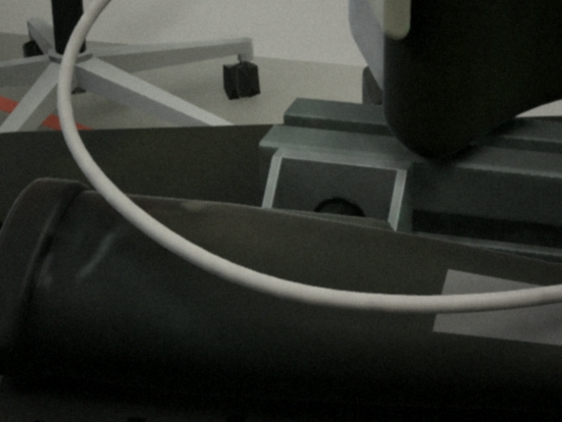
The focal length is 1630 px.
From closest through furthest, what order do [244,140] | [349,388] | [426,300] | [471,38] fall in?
[426,300] → [349,388] → [471,38] → [244,140]

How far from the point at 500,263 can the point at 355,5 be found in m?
0.142

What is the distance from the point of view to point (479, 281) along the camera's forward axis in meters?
0.391

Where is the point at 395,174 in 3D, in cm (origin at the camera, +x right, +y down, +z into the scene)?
(3.2, -1.0, 45.4)

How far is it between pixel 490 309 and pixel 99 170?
0.105m

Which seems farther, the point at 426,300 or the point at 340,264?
the point at 340,264

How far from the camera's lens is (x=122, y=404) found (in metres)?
0.419

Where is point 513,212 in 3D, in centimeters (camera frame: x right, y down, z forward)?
(6.5, 0.0, 45.5)

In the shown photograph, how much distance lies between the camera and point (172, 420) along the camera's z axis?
1.349ft

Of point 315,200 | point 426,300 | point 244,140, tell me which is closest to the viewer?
point 426,300

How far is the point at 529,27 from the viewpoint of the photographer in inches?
18.01

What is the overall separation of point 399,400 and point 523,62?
0.116 m

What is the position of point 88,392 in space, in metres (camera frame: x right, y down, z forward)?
(-0.050, 0.047, 0.424)

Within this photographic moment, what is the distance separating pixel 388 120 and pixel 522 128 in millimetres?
47

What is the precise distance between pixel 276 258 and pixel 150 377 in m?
0.044

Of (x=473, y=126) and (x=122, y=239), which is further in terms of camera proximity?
(x=473, y=126)

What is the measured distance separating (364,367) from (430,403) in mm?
20

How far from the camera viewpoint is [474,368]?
38.4 cm

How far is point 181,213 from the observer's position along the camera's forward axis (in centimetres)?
41.4

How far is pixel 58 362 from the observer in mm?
410

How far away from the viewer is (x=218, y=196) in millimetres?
565

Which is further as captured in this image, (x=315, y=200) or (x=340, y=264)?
(x=315, y=200)

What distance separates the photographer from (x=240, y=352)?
15.49 inches
